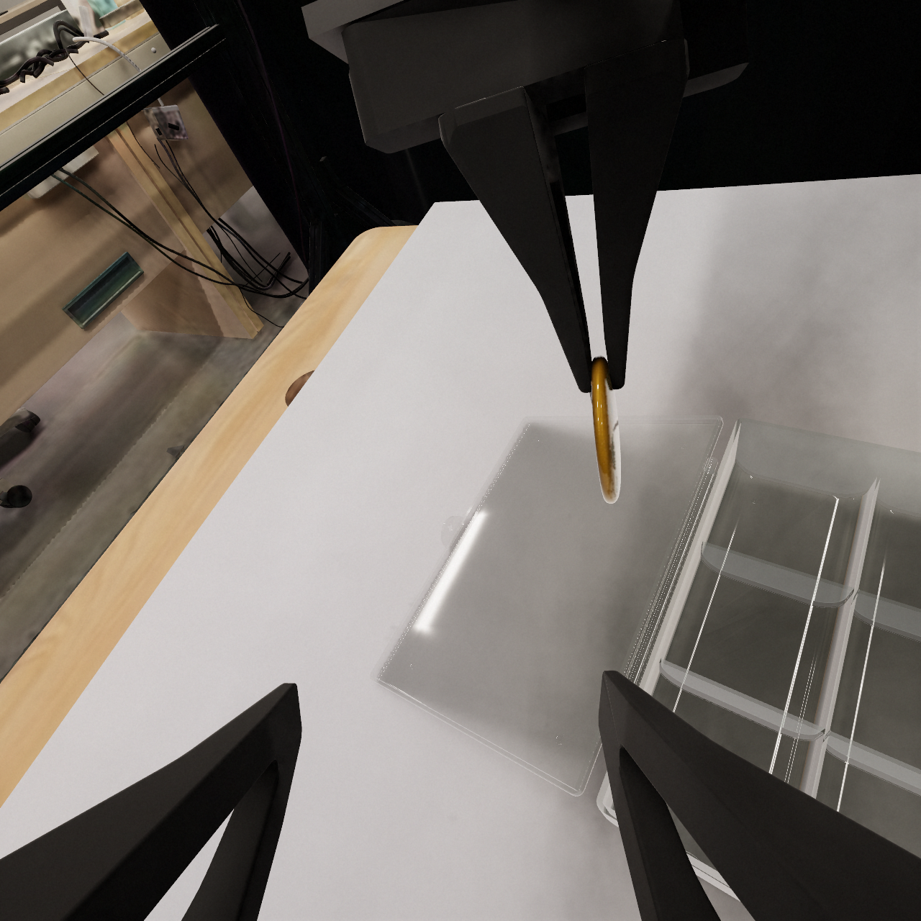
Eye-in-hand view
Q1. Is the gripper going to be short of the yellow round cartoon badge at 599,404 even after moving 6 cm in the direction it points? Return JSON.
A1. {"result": false}

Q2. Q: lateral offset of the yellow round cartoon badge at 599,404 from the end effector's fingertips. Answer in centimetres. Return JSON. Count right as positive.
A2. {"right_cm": 3.9}

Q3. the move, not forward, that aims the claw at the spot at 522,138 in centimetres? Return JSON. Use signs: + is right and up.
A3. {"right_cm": 1.6, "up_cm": 11.4}

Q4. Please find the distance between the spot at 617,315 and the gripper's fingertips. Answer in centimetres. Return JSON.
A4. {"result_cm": 10.3}

